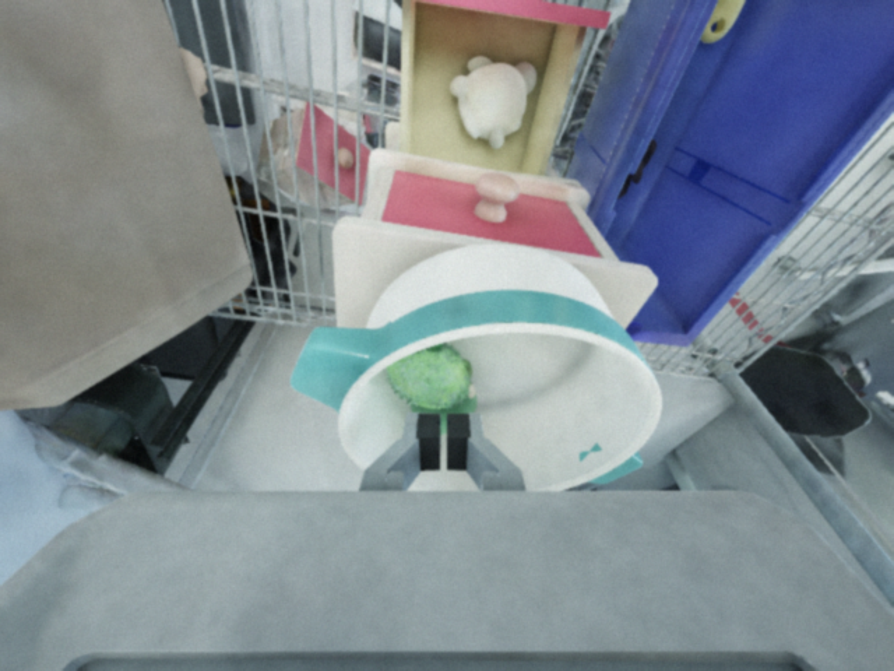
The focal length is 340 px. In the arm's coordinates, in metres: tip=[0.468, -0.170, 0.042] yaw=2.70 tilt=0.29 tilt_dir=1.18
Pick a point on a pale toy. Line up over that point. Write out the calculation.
Pale toy: at (486, 118)
Going straight down, the gripper lands at: (443, 390)
Error right in the image ≈ 0.036 m
Error up in the image ≈ 0.073 m
Image right, in the arm's axes = (cos(yaw), sin(yaw)) = (cos(2.70), sin(2.70)) = (-0.904, 0.427)
Image up, in the arm's axes = (-sin(yaw), cos(yaw)) = (-0.427, -0.904)
Move = error right × image right + error up × image up = 0.036 × (-0.904, 0.427) + 0.073 × (-0.427, -0.904) = (-0.064, -0.051) m
Target = tip + move = (0.468, -0.170) + (-0.064, -0.051) = (0.404, -0.221) m
Distance to move = √((-0.064)² + (-0.051)²) = 0.082 m
Lined up before the move (within 0.02 m)? 0.082 ≥ 0.02, so no
